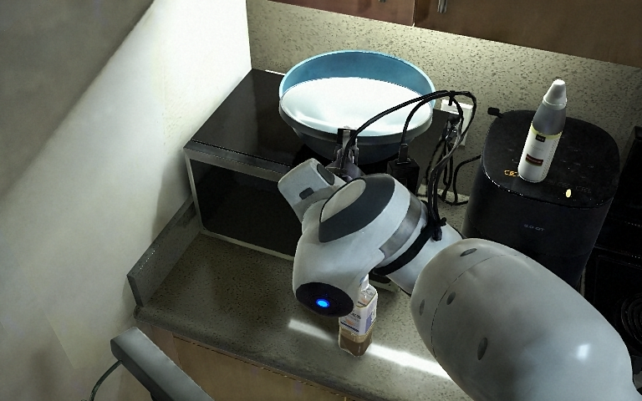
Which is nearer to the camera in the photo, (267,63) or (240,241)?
(240,241)

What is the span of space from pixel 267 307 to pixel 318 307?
59.7 centimetres

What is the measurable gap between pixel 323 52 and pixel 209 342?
696 millimetres

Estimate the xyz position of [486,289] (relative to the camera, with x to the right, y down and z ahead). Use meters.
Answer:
(0.114, 0.061, 0.415)

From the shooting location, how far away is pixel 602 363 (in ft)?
1.18

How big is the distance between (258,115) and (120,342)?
680 mm

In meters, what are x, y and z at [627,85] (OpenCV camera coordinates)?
(0.605, -0.227, 1.192)

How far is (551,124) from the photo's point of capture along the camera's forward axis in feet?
3.36

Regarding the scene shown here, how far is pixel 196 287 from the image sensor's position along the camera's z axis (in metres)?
1.31

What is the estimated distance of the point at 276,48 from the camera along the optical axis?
4.734 feet

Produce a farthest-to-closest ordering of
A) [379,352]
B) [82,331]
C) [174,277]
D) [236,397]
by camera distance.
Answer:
[236,397] → [174,277] → [379,352] → [82,331]

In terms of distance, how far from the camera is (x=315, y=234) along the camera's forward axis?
0.72m

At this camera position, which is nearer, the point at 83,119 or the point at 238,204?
the point at 83,119

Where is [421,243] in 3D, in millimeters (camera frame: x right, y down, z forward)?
(112, 48, 669)

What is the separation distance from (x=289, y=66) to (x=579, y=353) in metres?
1.20

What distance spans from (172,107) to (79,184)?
28.3cm

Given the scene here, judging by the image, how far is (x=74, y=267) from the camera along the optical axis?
1.05 metres

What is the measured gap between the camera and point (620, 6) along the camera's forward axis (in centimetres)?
82.0

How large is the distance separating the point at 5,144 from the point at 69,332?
40.3 centimetres

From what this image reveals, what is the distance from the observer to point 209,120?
1283 millimetres

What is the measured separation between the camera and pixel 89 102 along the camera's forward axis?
3.177ft

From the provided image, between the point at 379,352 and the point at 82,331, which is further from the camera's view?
the point at 379,352

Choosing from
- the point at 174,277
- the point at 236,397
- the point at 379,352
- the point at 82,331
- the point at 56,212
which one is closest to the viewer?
the point at 56,212
